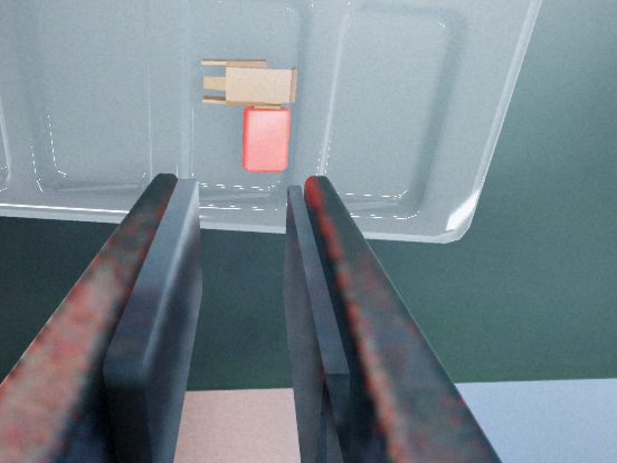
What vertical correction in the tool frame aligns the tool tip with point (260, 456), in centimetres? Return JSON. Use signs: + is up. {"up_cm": -31.6}
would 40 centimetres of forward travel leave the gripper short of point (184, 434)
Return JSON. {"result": false}
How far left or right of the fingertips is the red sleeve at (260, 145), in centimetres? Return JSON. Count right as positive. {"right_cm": 0.3}
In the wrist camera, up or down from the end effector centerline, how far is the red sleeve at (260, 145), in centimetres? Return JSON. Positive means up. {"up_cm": 1.3}
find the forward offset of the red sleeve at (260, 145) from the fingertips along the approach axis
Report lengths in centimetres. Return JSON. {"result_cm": 0.9}
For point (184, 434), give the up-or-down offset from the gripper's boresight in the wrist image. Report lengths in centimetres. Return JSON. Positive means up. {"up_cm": -31.2}
